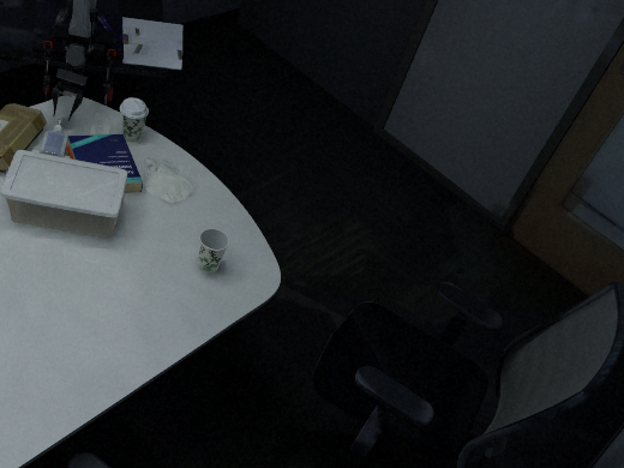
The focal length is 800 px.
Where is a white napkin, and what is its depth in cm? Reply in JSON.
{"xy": [174, 185], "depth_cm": 256.5}
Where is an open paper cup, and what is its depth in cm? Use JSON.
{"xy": [208, 255], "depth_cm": 228.4}
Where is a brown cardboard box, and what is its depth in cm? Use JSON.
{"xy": [13, 119], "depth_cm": 252.4}
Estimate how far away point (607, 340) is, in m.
2.11
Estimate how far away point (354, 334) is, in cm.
257.4
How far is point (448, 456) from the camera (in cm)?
236.8
